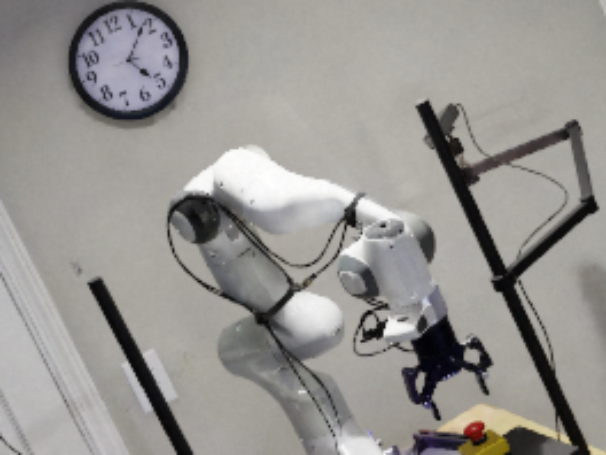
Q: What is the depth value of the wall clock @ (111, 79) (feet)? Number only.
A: 18
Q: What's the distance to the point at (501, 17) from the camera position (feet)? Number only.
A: 18
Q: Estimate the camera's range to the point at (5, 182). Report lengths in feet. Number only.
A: 18
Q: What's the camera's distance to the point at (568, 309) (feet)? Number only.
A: 19
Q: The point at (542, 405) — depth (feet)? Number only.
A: 19
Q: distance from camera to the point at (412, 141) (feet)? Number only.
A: 18
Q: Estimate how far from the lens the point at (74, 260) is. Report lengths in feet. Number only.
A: 18
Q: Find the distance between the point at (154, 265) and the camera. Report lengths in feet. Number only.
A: 18
